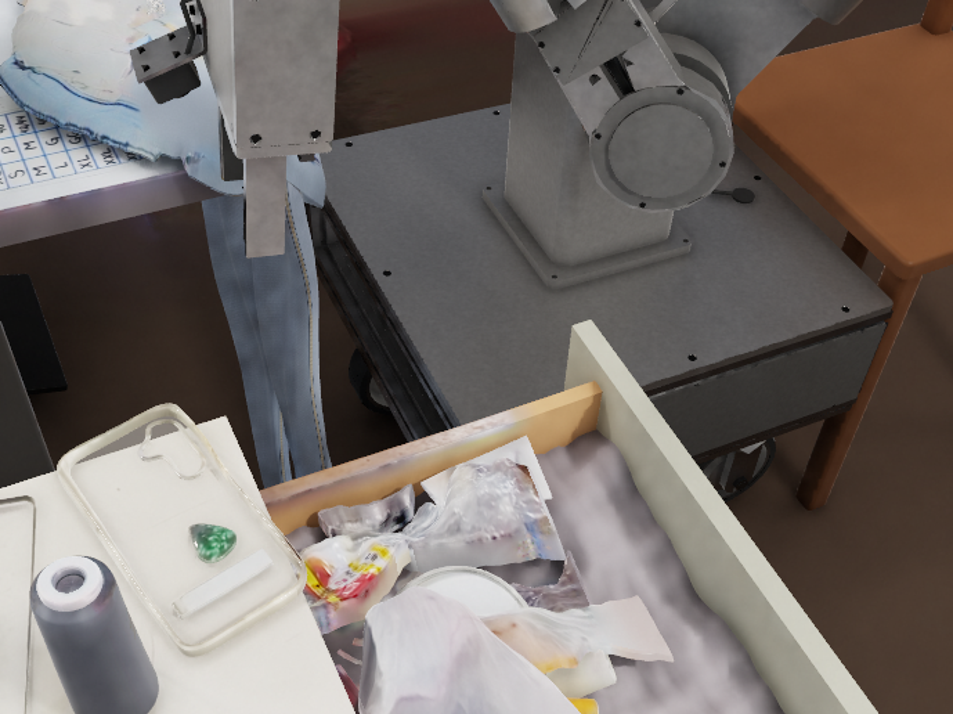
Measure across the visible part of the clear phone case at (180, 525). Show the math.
Actual size ~ 8.4 cm
Opposite edges: (119, 568), (240, 485)
Size in pixels = sqrt((240 - 119)**2 + (568 - 485)**2) = 147 px
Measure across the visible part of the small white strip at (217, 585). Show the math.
Actual size ~ 5.9 cm
Opposite edges: (175, 611), (268, 556)
Size in pixels = sqrt((268 - 175)**2 + (611 - 556)**2) = 108 px
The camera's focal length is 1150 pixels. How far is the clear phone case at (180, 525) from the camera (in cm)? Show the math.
Distance from the camera = focal length * actual size / size in pixels = 1150 * 8.4 / 147 = 65.7 cm
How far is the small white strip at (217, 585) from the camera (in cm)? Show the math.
Distance from the camera = focal length * actual size / size in pixels = 1150 * 5.9 / 108 = 62.8 cm
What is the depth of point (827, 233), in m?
2.031
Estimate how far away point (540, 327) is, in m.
1.218
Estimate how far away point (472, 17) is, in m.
2.448
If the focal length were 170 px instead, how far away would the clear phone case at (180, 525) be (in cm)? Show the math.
Distance from the camera = focal length * actual size / size in pixels = 170 * 8.4 / 147 = 9.7 cm
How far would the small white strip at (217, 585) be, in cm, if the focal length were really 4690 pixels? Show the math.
Distance from the camera = focal length * actual size / size in pixels = 4690 * 5.9 / 108 = 256.2 cm
